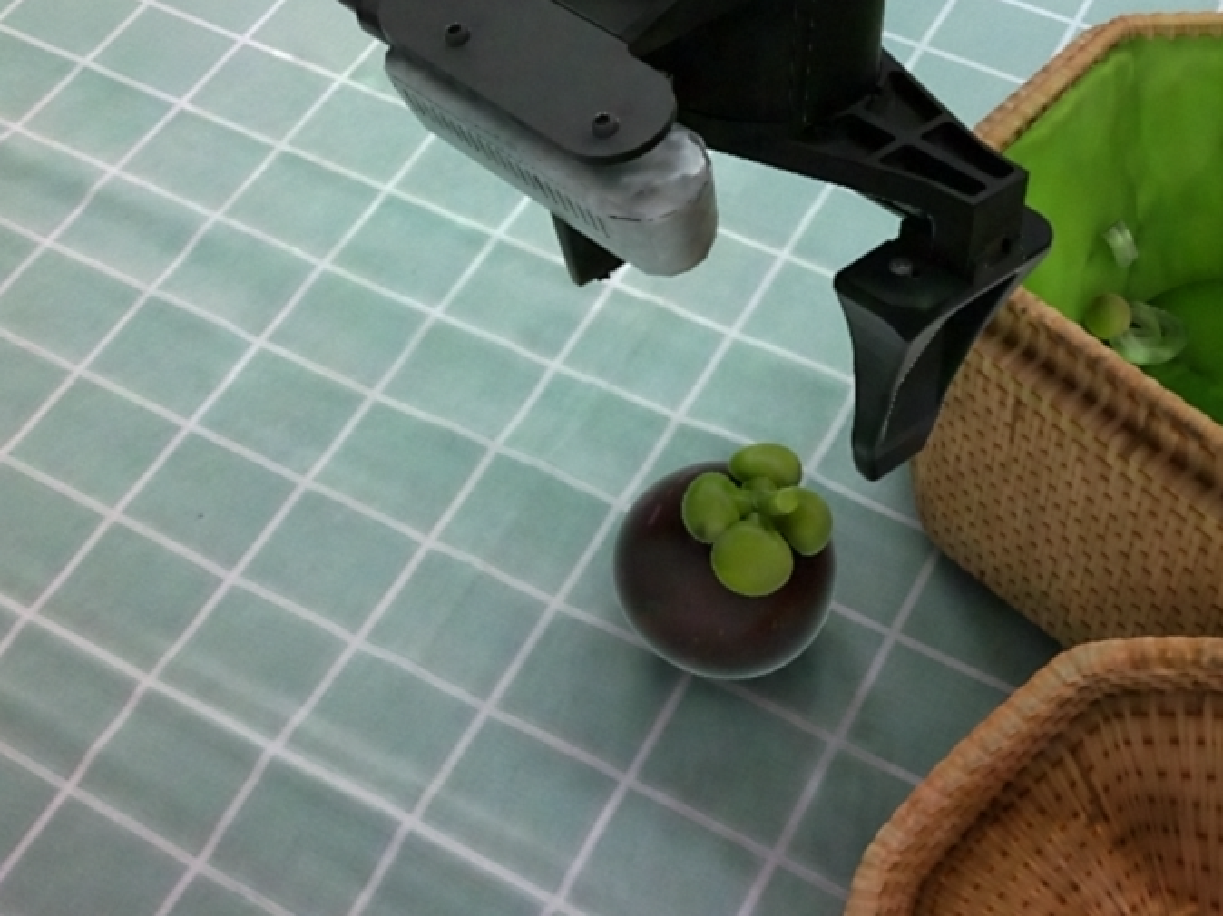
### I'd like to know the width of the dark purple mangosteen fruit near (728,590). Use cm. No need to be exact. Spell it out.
Six centimetres

